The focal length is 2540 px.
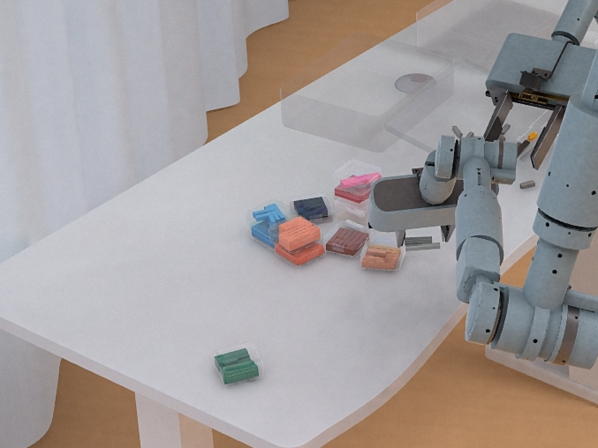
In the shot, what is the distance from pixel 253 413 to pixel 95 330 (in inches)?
11.34

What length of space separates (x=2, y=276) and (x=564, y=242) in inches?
39.86

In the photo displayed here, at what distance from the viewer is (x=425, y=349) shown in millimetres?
3204

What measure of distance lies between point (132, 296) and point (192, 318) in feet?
0.327

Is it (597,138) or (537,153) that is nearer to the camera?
(597,138)

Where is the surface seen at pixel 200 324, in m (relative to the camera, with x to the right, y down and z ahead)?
(-0.128, 0.129, 3.279)

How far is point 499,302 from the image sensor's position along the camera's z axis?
2704 mm

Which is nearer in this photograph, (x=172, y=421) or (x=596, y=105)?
(x=596, y=105)

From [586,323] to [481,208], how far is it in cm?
22.7

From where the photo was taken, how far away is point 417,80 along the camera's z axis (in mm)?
3802

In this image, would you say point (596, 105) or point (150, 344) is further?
point (150, 344)

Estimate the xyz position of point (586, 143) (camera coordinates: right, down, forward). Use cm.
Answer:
(29.4, -8.3, 260.7)

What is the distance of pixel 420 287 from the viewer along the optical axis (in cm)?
332.3

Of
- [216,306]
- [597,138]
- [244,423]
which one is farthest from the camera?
[216,306]

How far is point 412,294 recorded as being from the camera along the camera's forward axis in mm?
3309

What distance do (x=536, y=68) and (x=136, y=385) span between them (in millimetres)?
729

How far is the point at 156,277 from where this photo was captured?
3381 millimetres

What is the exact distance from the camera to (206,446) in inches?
135.80

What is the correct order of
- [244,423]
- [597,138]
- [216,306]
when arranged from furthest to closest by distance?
[216,306], [244,423], [597,138]

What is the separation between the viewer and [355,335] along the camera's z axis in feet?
10.617

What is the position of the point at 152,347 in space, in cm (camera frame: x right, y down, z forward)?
(-18.7, 15.7, 324.0)

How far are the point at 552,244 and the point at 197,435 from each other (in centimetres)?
89.9

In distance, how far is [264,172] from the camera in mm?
3603
